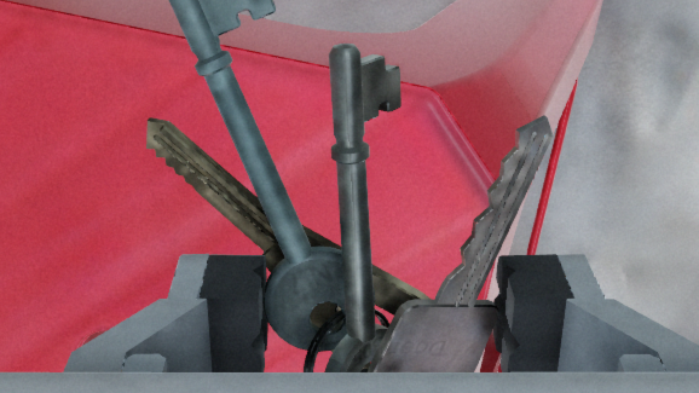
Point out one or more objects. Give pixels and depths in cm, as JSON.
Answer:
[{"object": "keys", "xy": [432, 335], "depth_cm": 16.7}]

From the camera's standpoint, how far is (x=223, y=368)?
0.161 meters

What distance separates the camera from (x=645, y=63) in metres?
0.752

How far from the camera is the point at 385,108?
0.158 metres

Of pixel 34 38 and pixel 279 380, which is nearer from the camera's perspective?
pixel 279 380

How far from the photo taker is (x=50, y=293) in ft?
1.282

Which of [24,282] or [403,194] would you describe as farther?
[24,282]

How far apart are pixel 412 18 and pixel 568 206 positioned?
0.194m

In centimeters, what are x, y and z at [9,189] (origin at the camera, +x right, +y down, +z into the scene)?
(-13.2, -0.3, 38.2)

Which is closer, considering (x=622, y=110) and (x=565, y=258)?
(x=565, y=258)

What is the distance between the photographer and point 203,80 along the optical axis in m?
0.354

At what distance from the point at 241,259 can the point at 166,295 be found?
0.728 feet

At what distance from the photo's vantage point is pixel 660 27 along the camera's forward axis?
74.3cm

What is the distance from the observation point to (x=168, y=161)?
0.168 meters

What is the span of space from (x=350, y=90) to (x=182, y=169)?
36 mm

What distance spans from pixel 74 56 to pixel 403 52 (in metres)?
0.124

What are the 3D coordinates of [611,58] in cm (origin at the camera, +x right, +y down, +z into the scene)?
(19.9, -10.5, 75.6)

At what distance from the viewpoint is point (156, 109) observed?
14.21 inches
